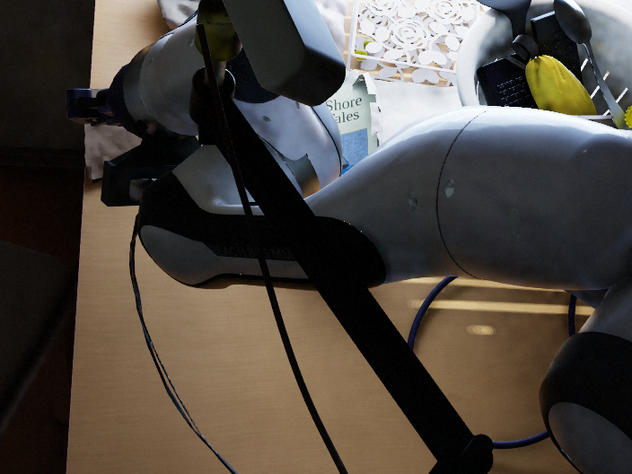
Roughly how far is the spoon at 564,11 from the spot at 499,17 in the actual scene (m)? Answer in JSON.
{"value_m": 0.072}
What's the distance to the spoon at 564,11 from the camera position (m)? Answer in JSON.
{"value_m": 1.152}
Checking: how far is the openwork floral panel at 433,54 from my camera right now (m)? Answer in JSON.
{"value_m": 1.260}
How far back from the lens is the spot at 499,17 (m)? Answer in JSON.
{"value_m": 1.144}
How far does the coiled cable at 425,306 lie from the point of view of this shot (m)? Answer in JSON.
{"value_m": 1.123}
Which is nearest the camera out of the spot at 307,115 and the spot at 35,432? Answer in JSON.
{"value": "spot at 307,115"}
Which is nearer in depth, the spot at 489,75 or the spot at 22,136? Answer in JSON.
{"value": "spot at 489,75"}
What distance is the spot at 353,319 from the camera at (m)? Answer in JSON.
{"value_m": 0.555}
